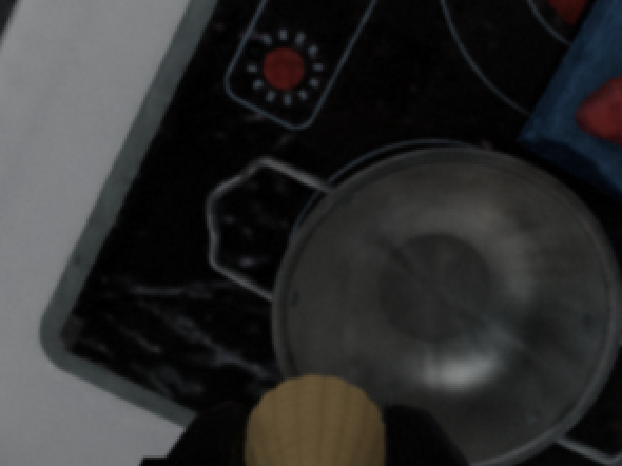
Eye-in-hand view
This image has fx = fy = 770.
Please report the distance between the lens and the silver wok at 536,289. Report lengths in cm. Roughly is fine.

About 23 cm.

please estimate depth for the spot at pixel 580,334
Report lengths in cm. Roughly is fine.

It's 22 cm away.

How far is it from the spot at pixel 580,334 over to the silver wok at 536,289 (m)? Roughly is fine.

~0.02 m

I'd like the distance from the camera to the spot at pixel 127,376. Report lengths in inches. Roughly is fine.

The depth is 10 in.

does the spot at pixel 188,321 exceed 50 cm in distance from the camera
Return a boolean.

False

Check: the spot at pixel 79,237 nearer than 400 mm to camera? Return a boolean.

True

